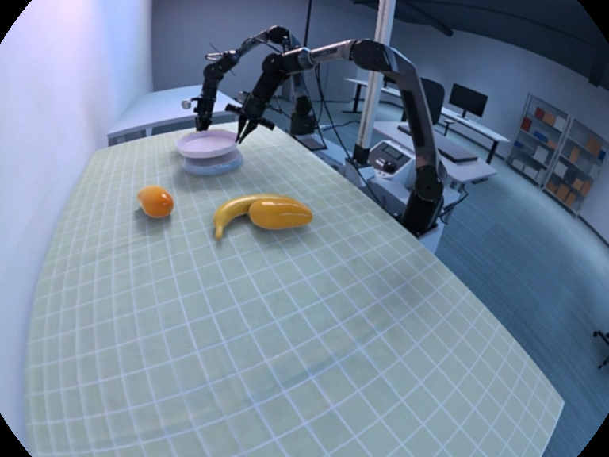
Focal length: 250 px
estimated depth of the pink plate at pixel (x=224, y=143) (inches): 25.7
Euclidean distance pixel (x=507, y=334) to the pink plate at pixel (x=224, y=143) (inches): 32.5
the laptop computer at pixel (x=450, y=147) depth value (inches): 33.9
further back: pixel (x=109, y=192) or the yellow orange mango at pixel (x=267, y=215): pixel (x=109, y=192)
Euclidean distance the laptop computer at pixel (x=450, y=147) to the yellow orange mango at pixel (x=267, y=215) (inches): 33.9
